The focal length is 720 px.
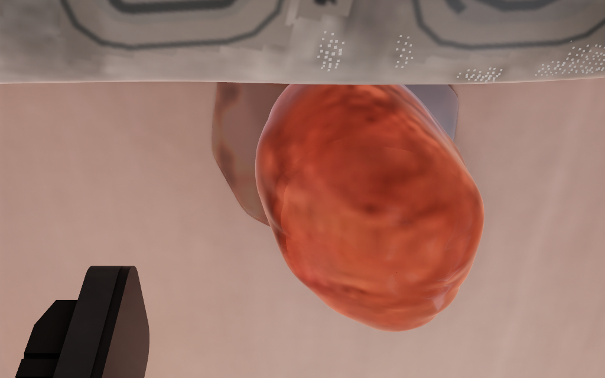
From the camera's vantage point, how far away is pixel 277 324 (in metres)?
0.30

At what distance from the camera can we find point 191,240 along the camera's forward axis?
268 millimetres

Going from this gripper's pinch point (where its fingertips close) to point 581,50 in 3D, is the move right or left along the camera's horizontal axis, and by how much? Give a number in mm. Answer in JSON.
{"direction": "right", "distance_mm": 35}

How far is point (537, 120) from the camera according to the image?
235 mm

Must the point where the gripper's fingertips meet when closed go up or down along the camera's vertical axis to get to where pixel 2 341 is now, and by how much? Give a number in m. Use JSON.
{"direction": "down", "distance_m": 0.049}

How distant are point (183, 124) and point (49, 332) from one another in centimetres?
13.4

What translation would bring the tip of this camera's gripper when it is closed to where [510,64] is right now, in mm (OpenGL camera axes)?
(23, 38, -5)

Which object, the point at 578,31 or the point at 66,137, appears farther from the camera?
the point at 66,137

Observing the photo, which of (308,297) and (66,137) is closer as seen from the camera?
(66,137)

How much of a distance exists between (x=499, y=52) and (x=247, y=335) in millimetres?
201

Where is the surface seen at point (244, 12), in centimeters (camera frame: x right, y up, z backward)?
(-1.0, 3.1, -12.7)

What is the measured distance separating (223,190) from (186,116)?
32 mm

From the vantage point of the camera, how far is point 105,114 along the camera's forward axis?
0.23 m

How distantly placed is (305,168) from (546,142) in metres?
0.10

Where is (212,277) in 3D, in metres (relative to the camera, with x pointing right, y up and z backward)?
(-0.035, -0.035, -0.281)

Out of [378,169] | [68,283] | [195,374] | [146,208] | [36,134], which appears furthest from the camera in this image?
[195,374]

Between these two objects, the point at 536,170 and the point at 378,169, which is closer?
the point at 378,169

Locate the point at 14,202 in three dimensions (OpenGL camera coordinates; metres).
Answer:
(-0.102, -0.005, -0.256)

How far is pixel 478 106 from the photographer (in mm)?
231

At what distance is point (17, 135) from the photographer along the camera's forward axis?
0.781 feet

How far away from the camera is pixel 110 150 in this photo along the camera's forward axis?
0.24 meters

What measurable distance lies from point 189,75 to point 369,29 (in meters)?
0.04

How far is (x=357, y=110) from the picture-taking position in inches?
7.44

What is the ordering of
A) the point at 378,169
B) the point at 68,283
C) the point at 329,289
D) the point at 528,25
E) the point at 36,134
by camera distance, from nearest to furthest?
the point at 528,25, the point at 378,169, the point at 329,289, the point at 36,134, the point at 68,283

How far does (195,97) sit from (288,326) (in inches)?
4.52

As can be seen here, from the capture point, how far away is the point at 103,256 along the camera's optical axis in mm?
273

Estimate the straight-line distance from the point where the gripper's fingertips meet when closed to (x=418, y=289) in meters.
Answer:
0.08
